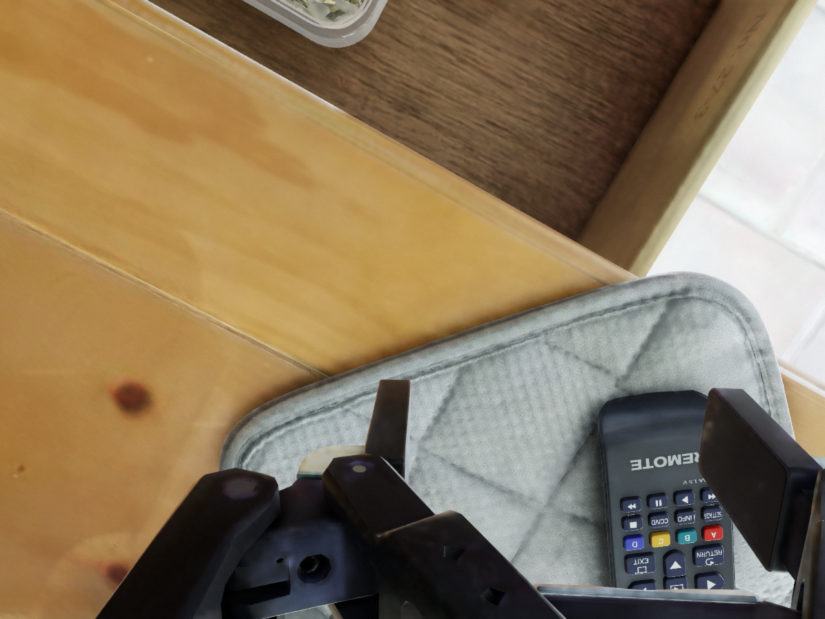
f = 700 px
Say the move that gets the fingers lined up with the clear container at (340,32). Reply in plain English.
Translate 8.4 cm left and 9.9 cm up.
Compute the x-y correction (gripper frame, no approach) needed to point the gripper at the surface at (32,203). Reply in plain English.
It's 17.0 cm left and 3.3 cm up.
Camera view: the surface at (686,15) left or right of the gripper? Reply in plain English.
Looks like right.
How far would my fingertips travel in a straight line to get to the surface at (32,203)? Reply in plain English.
I'd put it at 19.5 cm.
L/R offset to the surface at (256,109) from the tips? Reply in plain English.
9.0 cm left, more or less.
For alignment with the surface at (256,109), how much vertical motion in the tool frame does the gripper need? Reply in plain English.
Target offset 6.4 cm up.
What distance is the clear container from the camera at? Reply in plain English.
Roughly 40.1 cm.
